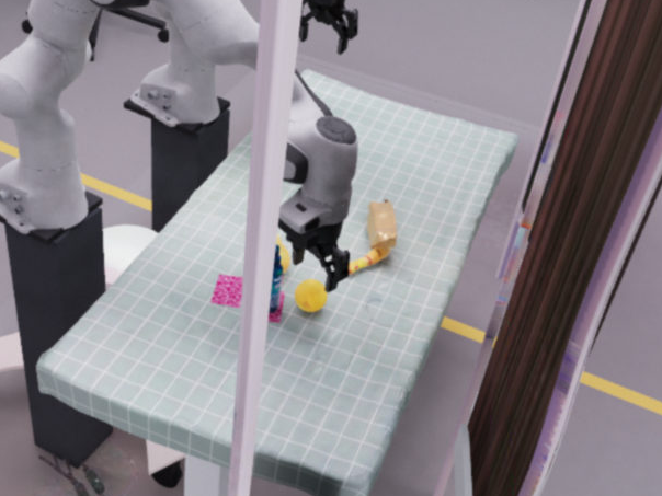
Prompt: Quick sanity check: the yellow ball at (308, 301) more than 1 meter out from the camera?
Response: yes

Prompt: Camera-wise, point (25, 314) or point (45, 21), which is closer?
Response: point (45, 21)

Prompt: Of point (307, 160) and point (87, 223), which one is farther from the camera?
Response: point (87, 223)

Prompt: In this image, is point (73, 306) over 5 meters away from the camera?
Response: no

Prompt: What's the distance to point (209, 111) from the camera position? I need it in m. Number only.
Response: 2.20

Prompt: how about point (171, 56), is it farther than 4 meters from the camera
Response: no

Prompt: The yellow ball at (308, 301) to point (25, 314), how far? I need it in m. Number only.
Response: 0.72

